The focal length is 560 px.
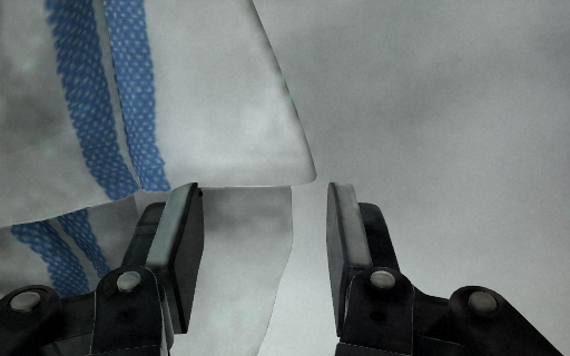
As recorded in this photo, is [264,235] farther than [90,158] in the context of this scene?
Yes

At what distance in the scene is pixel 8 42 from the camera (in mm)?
116

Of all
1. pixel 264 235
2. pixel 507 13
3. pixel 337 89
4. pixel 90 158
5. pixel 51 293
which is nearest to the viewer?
pixel 51 293

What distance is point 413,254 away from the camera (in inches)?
15.12

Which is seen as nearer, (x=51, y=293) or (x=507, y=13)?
(x=51, y=293)

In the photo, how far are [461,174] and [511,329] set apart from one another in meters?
0.254

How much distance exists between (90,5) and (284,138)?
59mm

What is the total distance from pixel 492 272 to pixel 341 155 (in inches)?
4.98

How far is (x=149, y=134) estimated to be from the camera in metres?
0.143

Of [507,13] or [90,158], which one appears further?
[507,13]

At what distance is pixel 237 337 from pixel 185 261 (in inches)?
2.68

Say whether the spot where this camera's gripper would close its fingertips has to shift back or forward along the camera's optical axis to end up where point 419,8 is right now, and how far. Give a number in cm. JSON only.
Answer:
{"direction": "forward", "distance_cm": 14.7}

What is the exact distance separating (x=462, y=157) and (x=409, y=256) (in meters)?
0.084

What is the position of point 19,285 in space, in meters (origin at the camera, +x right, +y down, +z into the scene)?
(-0.060, 0.024, 0.126)

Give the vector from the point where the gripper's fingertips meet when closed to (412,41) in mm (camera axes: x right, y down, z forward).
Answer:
(77, -85, 157)

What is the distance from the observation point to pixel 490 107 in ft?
1.045

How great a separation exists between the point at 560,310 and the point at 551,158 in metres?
0.112

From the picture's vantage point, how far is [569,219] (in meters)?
0.336

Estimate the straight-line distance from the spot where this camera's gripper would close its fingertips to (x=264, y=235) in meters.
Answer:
0.017

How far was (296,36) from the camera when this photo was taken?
33.5 cm

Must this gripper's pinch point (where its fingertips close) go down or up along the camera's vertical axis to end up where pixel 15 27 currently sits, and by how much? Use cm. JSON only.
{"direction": "up", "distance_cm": 4.0}

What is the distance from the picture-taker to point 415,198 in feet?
1.189

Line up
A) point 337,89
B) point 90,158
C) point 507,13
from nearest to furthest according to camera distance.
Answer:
point 90,158, point 507,13, point 337,89

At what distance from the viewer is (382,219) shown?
0.457ft

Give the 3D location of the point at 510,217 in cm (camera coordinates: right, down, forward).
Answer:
(13.9, 2.4, 34.8)

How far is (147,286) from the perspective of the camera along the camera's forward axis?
111 mm

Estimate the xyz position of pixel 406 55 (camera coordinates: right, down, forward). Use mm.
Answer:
(69, -70, 319)
